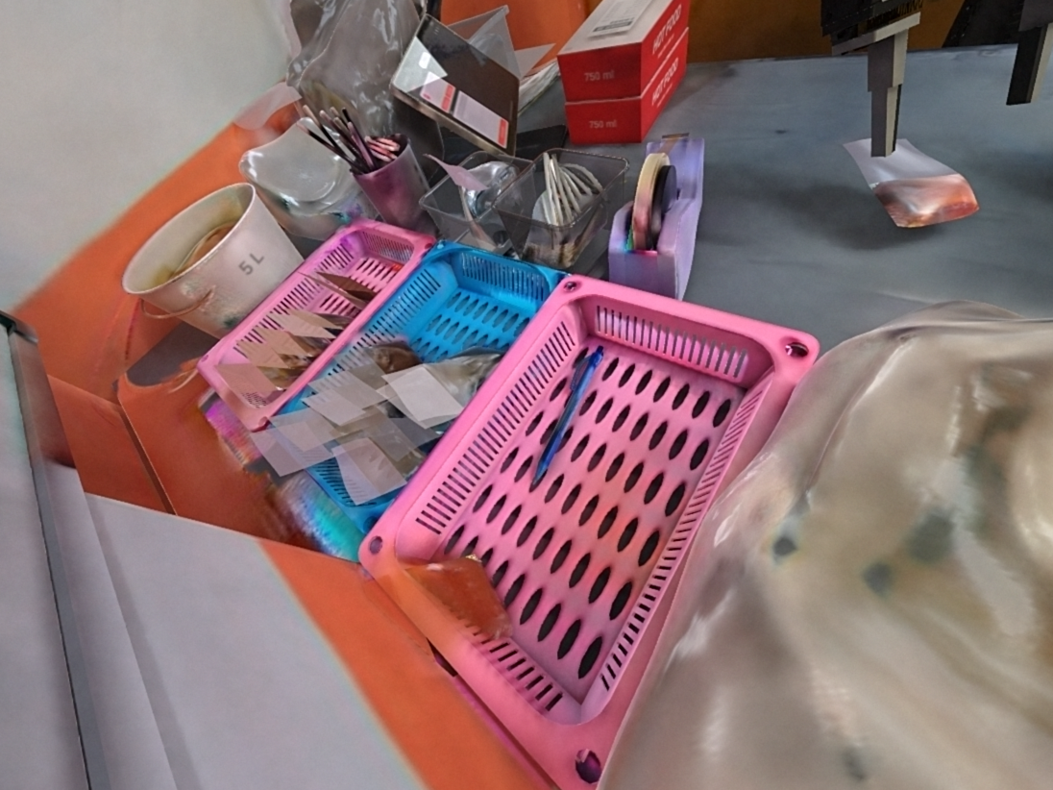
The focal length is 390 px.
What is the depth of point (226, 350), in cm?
52.4
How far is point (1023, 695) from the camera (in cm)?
11.2
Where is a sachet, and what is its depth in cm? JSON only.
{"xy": [450, 586], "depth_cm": 27.4}
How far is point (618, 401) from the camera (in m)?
0.338
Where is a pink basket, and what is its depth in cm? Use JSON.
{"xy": [588, 717], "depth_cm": 21.6}
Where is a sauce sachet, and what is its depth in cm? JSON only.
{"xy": [921, 199], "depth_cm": 32.1}
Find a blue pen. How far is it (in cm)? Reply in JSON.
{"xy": [567, 414], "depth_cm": 33.7}
